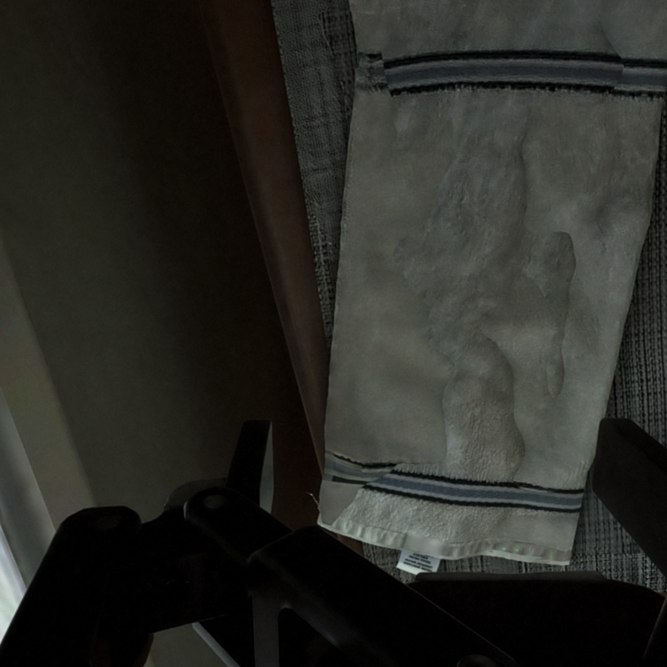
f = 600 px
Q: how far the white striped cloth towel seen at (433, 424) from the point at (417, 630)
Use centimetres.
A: 28.2
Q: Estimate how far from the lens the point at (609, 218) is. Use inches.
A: 12.1
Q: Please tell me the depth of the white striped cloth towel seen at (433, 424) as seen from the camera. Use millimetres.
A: 352
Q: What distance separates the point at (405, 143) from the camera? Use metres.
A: 0.311
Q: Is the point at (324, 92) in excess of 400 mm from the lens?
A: no
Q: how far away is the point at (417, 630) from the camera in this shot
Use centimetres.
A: 7.5
